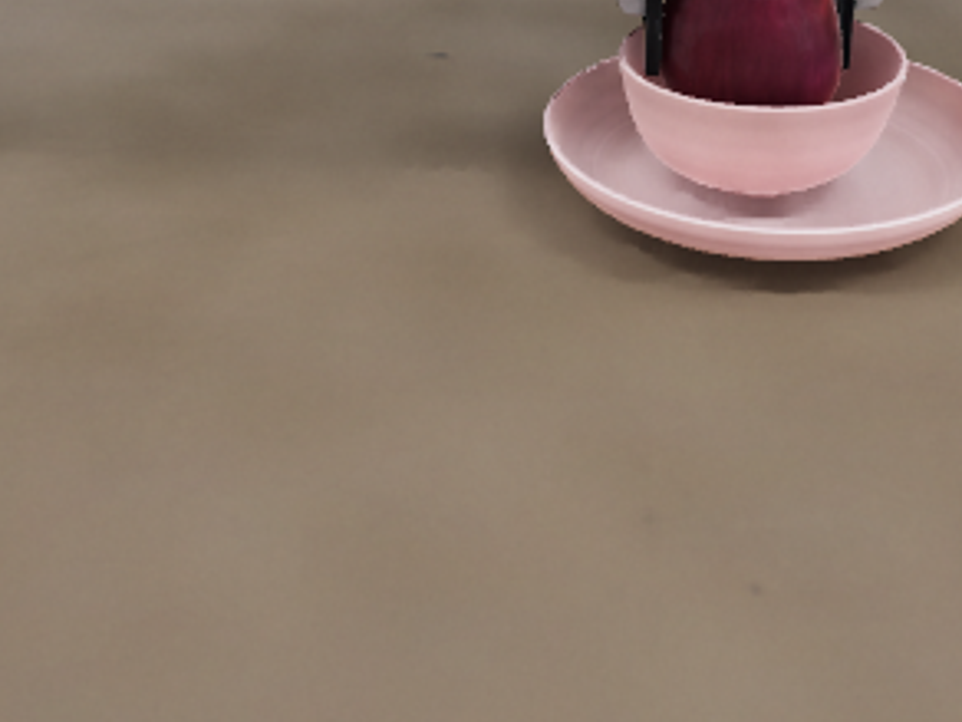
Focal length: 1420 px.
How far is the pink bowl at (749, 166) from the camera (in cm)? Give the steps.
Real size ~ 10.4 cm
Opposite edges: (633, 114), (892, 106)
Size in the image = sqrt((892 - 633)**2 + (114 - 106)**2) = 259 px
Depth = focal length * real size / size in the image = 1420 * 10.4 / 259 = 57.0 cm
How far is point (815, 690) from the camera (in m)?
0.377
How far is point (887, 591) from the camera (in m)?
0.409
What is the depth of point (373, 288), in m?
0.559
